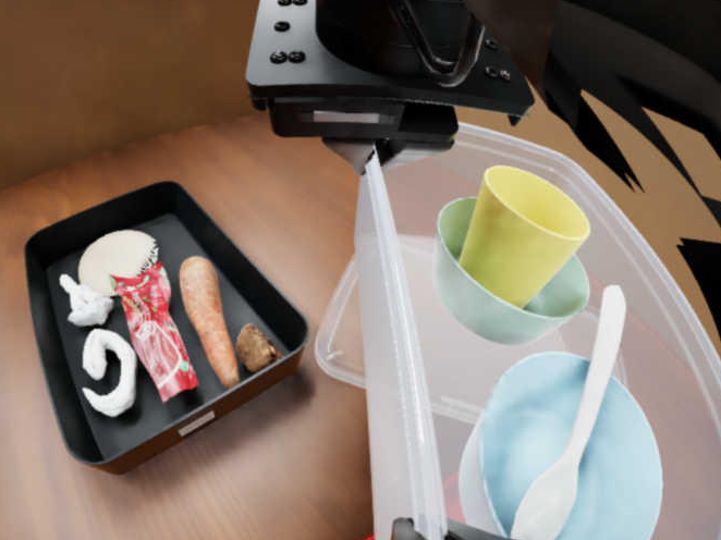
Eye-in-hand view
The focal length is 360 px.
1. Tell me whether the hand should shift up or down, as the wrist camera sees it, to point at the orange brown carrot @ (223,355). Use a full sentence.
In the camera picture, the jaws need to travel toward the orange brown carrot by going up.
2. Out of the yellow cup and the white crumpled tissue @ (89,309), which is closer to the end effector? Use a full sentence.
Of the white crumpled tissue @ (89,309) and the yellow cup, the fingertips are closer to the yellow cup.
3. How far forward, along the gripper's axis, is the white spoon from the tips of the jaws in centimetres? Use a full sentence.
Counting only the direction the gripper points, the white spoon is ahead of the jaw tips by 5.8 centimeters.
